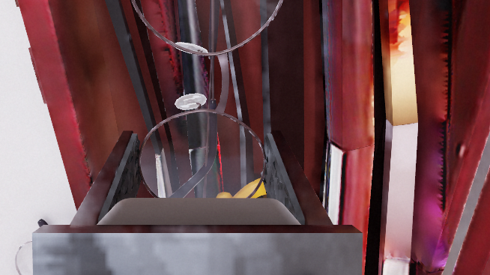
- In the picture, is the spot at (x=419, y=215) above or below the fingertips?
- In the picture, the spot at (x=419, y=215) is below the fingertips.
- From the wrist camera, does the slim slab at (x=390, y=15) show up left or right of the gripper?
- That's right.
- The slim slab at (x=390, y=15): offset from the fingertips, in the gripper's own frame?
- Go 0.101 m right, 0.048 m up and 0.065 m forward.
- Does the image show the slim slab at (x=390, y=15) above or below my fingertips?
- In the image, the slim slab at (x=390, y=15) is above the fingertips.
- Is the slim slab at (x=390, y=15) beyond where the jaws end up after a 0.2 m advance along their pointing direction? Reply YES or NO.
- NO.
